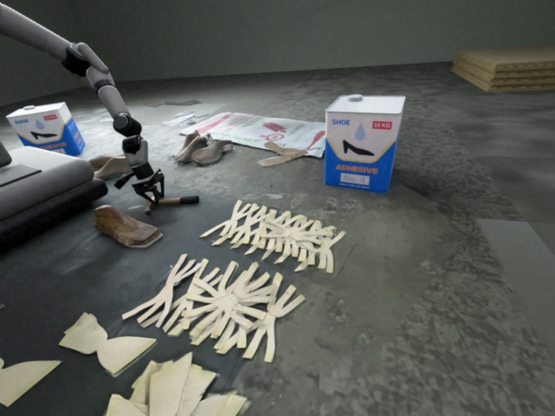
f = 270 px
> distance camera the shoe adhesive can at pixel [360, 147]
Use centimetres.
about 87.8 cm
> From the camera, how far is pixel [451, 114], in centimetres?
about 157.4 cm
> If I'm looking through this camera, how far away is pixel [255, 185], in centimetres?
about 105.4 cm
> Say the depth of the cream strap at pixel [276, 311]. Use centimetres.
about 57.1 cm
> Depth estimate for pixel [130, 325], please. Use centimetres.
about 57.5 cm
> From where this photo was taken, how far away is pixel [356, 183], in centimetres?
about 95.2 cm
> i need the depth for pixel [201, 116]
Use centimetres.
about 202.3 cm
